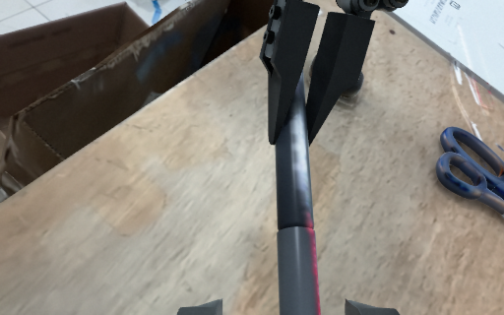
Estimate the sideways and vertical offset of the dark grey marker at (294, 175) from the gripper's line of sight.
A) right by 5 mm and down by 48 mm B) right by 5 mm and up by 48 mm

B) right by 5 mm and up by 48 mm

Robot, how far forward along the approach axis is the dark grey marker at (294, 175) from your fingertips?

13 mm

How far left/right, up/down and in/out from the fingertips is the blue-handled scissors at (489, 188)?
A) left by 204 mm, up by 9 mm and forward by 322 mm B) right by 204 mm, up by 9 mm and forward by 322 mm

B) right by 204 mm, up by 9 mm and forward by 322 mm

